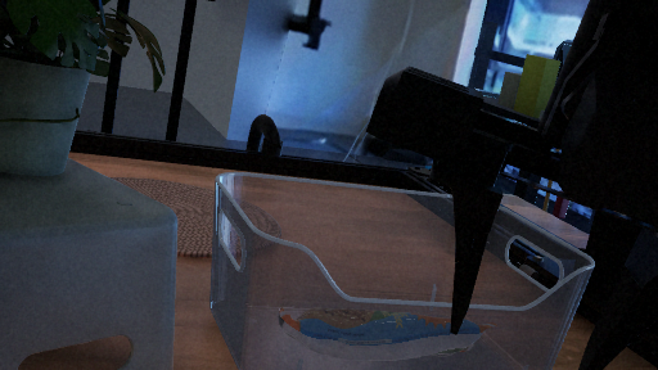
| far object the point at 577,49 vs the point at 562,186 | The point at 577,49. |
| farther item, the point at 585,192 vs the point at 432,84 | The point at 432,84. |
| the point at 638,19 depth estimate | 30.8 cm. |
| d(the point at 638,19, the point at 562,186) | 7.7 cm. |
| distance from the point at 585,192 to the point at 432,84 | 8.1 cm. |
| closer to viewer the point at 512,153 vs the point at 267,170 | The point at 512,153. |
